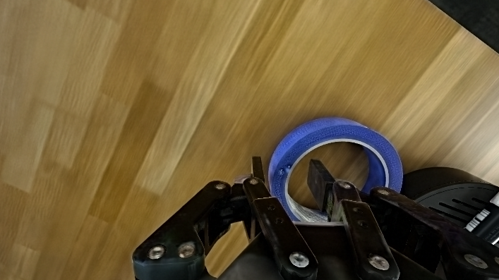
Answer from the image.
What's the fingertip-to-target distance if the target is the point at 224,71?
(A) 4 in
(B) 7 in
A
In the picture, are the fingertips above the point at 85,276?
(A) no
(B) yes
B
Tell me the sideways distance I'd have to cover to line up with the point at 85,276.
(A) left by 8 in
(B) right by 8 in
A
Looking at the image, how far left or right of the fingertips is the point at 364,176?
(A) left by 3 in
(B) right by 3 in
B
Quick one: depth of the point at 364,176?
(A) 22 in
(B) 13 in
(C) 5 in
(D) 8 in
D
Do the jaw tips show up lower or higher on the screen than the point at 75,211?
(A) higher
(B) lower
A
